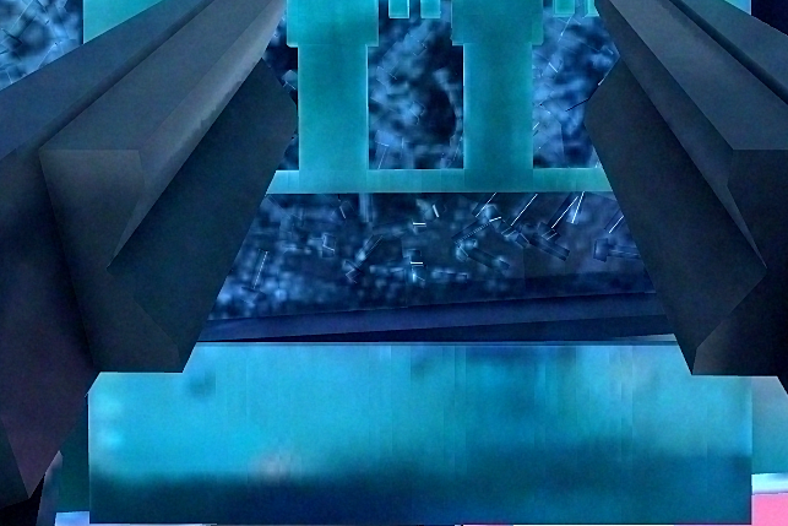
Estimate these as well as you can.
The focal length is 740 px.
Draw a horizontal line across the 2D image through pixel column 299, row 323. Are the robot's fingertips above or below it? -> above
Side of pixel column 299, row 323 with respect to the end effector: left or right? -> left
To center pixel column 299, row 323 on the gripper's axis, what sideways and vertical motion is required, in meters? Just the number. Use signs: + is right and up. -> (-0.026, -0.055)
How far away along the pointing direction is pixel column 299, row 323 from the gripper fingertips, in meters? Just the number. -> 0.007
